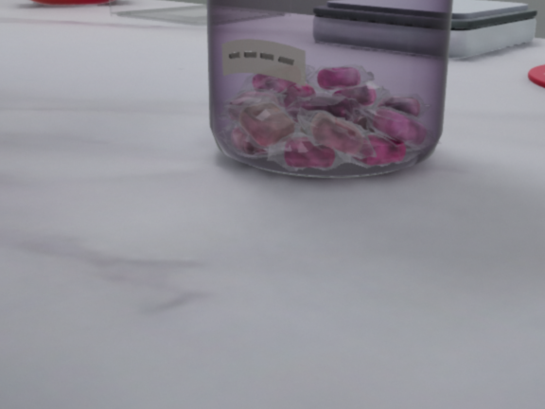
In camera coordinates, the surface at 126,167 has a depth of 234 mm.
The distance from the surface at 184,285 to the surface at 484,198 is 96 mm.
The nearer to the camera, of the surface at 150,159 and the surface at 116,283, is the surface at 116,283.
